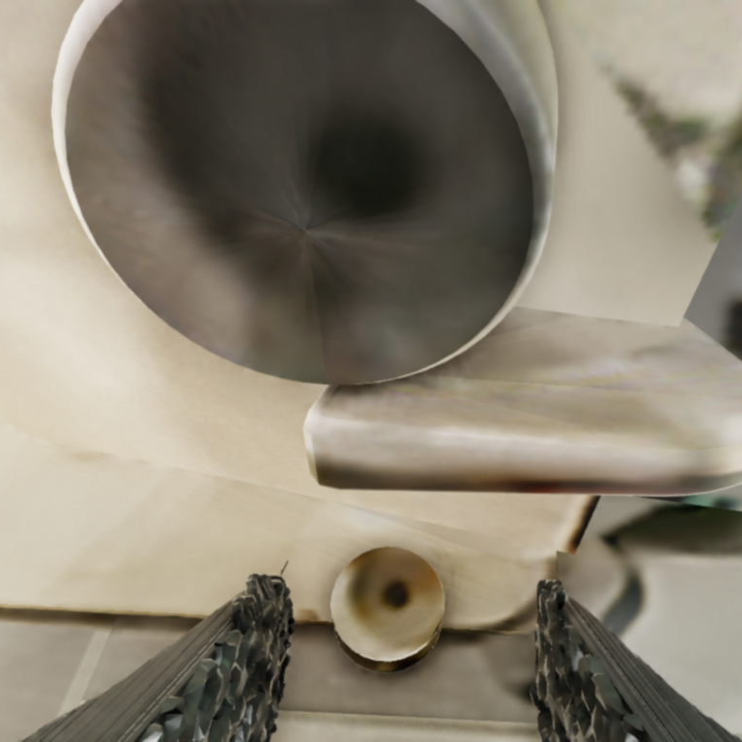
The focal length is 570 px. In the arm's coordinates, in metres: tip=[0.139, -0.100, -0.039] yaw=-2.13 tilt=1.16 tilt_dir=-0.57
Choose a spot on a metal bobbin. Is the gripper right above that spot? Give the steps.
Metal bobbin: at (387, 582)
Spot straight below the gripper: (407, 678)
Error right in the picture ≈ -0.005 m
Error up in the picture ≈ 0.015 m
Picture right, in the arm's axes = (cos(yaw), sin(yaw)) = (cos(-2.13), sin(-2.13)) = (-0.531, -0.848)
Picture up, in the arm's axes = (-sin(yaw), cos(yaw)) = (0.848, -0.531)
Move = error right · picture right + error up · picture up = -0.005 · (-0.531, -0.848) + 0.015 · (0.848, -0.531) = (0.015, -0.004) m
Goal = tip + move = (0.139, -0.100) + (0.015, -0.004) = (0.154, -0.104) m
Length of the move = √(0.015² + (-0.004)²) = 0.016 m
Lined up (within 0.02 m)? 0.016 < 0.02, so yes
